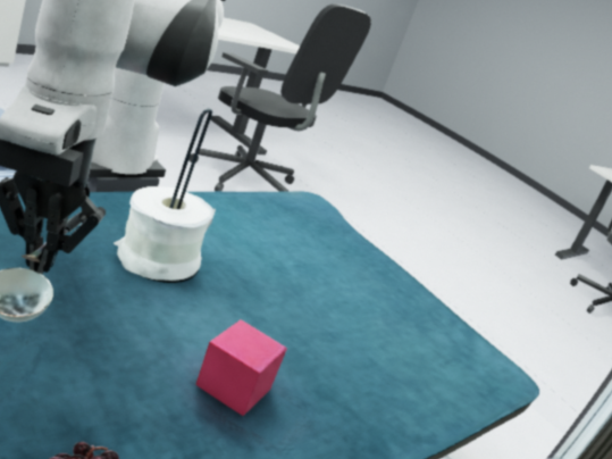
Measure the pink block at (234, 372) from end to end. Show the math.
Real span: about 9.8 cm
Opposite edges: (218, 399), (260, 331)
Apparent span = sqrt((260 - 218)^2 + (399 - 331)^2) = 80 px
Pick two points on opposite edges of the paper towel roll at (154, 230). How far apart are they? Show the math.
Real span: about 12.0 cm
Opposite edges: (127, 223), (202, 244)
Apparent span = sqrt((202 - 127)^2 + (244 - 223)^2) = 78 px
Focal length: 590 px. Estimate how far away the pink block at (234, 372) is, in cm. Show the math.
Distance = focal length * real span / apparent span = 590 * 9.8 / 80 = 72.3 cm
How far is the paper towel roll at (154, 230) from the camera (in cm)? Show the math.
Distance = focal length * real span / apparent span = 590 * 12.0 / 78 = 90.8 cm
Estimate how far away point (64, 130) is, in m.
0.474
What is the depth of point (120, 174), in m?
1.144
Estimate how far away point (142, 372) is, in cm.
70.3
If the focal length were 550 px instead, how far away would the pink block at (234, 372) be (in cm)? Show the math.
Distance = focal length * real span / apparent span = 550 * 9.8 / 80 = 67.4 cm
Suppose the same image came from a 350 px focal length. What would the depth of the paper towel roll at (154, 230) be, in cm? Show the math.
Distance = focal length * real span / apparent span = 350 * 12.0 / 78 = 53.8 cm
